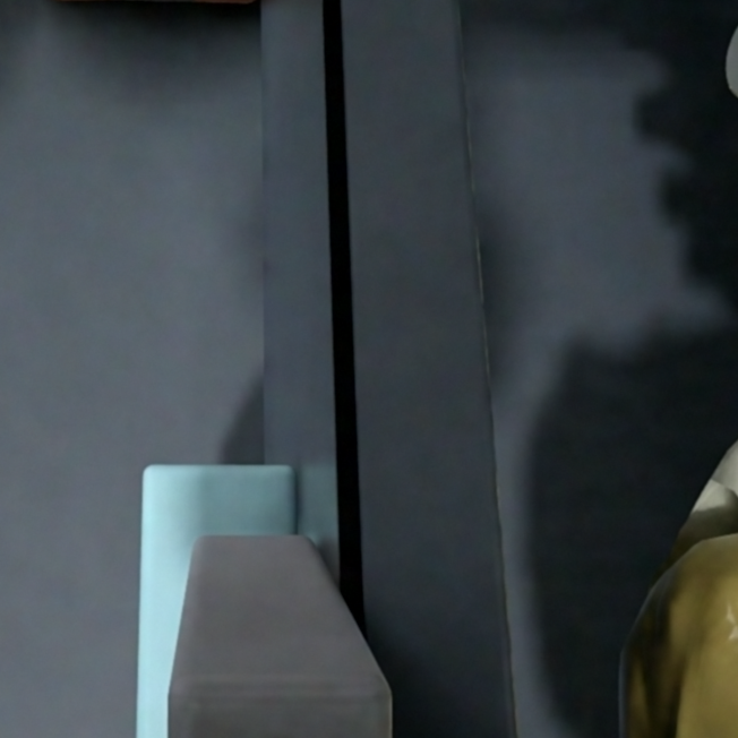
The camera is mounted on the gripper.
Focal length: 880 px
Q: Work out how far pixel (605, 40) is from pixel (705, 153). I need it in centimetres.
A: 11.5 centimetres.
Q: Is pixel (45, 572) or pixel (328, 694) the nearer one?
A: Pixel (328, 694).
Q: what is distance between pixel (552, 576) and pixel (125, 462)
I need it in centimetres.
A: 28.2 centimetres.
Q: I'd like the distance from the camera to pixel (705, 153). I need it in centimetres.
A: 68.7 centimetres.
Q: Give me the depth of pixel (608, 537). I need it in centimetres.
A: 59.0 centimetres.
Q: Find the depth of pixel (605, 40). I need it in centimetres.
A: 70.4 centimetres.
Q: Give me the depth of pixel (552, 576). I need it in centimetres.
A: 57.6 centimetres.
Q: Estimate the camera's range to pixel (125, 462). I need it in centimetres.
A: 55.2 centimetres.
